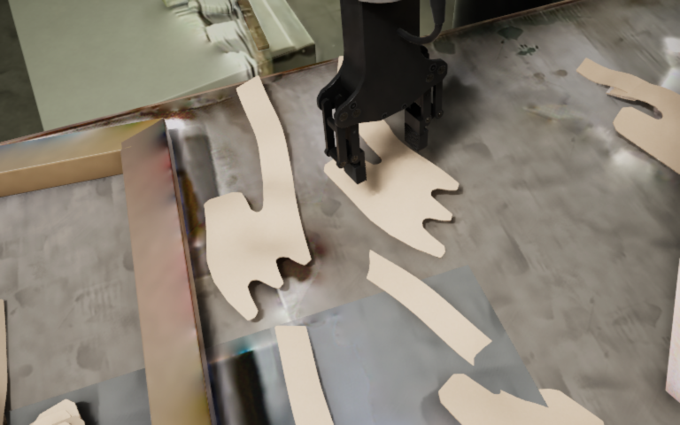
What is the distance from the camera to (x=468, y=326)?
487 millimetres

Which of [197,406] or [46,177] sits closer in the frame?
[197,406]

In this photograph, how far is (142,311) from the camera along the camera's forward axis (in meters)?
0.475

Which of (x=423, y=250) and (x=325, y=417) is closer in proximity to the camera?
(x=325, y=417)

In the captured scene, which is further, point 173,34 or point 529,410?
point 173,34

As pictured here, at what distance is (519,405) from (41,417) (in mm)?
299

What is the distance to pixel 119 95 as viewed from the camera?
1749mm

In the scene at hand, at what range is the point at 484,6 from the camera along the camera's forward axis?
927 millimetres

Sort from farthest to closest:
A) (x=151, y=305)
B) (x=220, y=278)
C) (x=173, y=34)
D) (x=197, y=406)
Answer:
(x=173, y=34) → (x=220, y=278) → (x=151, y=305) → (x=197, y=406)

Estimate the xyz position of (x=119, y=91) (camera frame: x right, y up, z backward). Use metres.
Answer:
(-0.540, 0.295, -1.757)

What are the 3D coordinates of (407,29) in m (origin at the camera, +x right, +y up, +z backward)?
(0.042, 0.113, -0.445)

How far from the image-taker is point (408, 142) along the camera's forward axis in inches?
21.32

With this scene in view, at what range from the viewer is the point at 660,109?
0.595 m

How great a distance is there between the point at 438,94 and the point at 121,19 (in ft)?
5.362

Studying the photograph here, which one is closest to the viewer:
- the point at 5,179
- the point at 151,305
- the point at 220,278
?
the point at 151,305

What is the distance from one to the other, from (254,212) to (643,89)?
1.130 feet

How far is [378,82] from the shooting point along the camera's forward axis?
1.508ft

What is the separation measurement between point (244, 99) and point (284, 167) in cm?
8.2

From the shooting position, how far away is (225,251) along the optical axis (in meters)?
0.525

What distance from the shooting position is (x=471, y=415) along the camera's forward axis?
0.444 m

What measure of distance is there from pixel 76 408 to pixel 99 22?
168.5 cm

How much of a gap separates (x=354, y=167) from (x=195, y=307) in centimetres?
14.6

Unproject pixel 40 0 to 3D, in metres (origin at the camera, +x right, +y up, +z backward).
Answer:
(-0.835, 0.590, -2.002)
